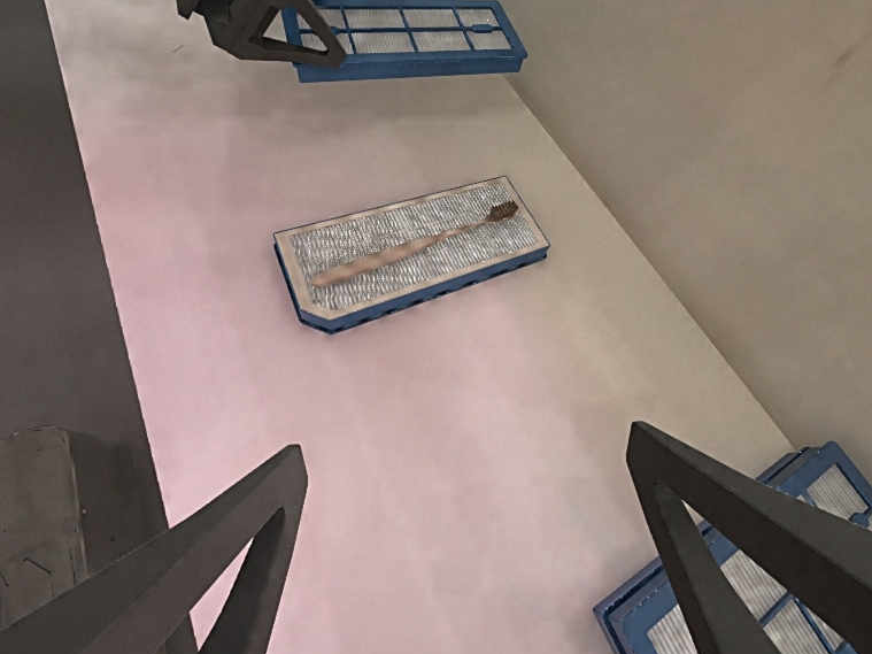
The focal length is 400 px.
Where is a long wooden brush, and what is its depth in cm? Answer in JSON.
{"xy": [350, 270], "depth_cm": 27.8}
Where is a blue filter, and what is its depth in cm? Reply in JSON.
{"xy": [633, 587], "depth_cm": 23.1}
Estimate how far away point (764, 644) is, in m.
0.076
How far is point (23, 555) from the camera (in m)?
0.587
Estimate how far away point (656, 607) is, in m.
0.211
